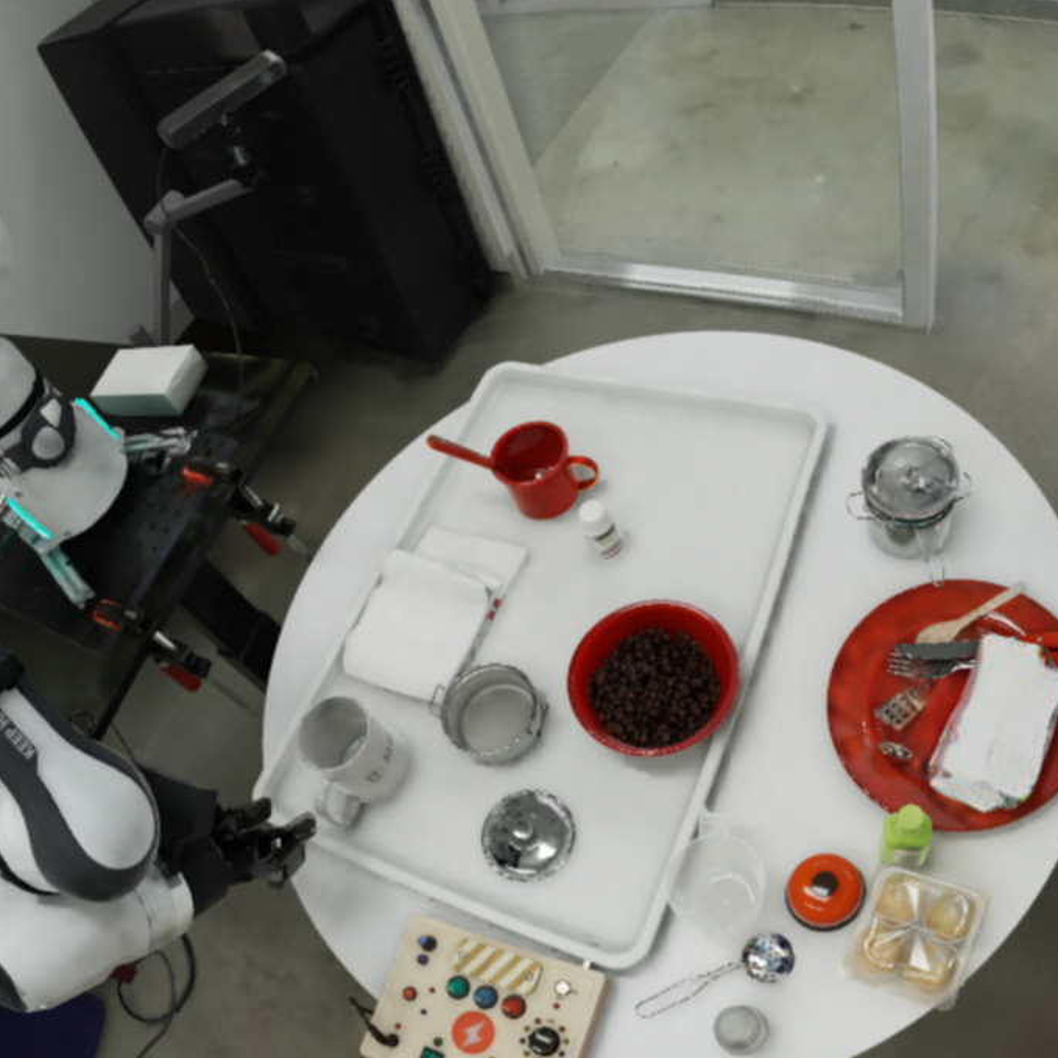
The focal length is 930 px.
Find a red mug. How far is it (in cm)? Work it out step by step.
Pixel: (524, 449)
Edge pixels: (503, 433), (573, 503)
Apparent span = sqrt((573 - 503)**2 + (503 - 433)**2) = 99 px
Actual span ~ 11.2 cm
Depth = focal length * actual span / apparent span = 930 * 11.2 / 99 = 105.2 cm
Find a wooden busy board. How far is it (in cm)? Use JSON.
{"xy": [532, 1033], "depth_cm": 68.2}
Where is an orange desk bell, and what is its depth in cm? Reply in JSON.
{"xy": [820, 907], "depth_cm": 70.5}
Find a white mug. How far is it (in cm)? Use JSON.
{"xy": [337, 730], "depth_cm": 90.8}
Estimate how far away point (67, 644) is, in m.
0.94
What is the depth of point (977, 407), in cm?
192.6
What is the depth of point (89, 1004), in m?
1.43
